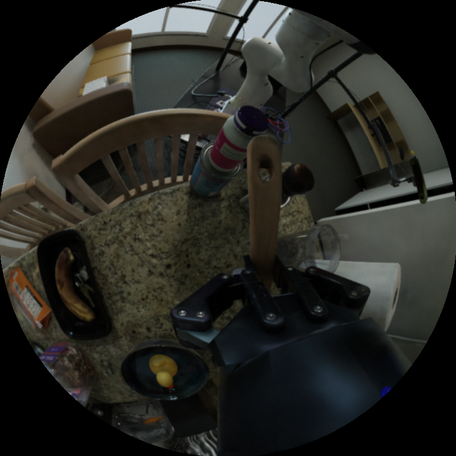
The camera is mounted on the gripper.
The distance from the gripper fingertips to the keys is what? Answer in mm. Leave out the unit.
347
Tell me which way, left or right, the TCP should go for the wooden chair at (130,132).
left
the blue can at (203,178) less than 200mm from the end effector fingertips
yes
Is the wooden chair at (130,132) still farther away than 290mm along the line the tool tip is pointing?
no
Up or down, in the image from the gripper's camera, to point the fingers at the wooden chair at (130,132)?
up
